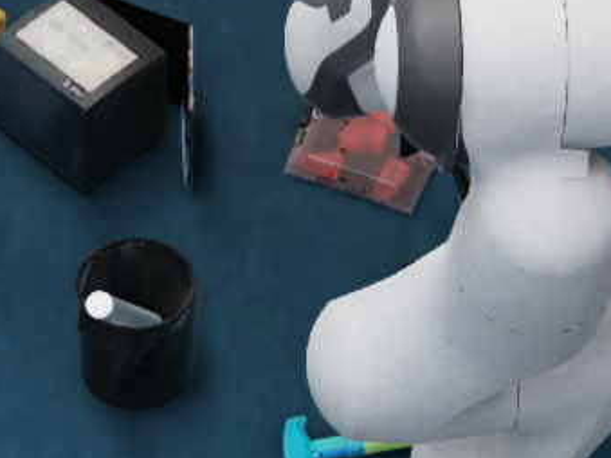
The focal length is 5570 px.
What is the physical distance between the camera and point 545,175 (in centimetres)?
339.5

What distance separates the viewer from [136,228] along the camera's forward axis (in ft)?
13.760

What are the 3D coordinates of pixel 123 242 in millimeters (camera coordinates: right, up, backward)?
(-133, -10, -4060)

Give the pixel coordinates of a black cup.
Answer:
(119, 357)

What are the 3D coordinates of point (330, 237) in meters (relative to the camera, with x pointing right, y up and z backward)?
(0.019, -0.006, -4.192)

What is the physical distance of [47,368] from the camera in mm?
4106

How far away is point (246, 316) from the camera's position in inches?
163.05

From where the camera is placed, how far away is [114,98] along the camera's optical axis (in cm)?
416.0

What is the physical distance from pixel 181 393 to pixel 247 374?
53mm

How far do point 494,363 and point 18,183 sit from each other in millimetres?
769

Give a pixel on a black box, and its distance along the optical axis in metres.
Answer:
[76, 89], 4.153 metres

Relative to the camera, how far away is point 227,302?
163.38 inches

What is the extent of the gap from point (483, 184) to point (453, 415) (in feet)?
0.825

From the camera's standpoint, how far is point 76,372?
4104mm

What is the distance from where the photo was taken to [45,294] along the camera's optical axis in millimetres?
4151
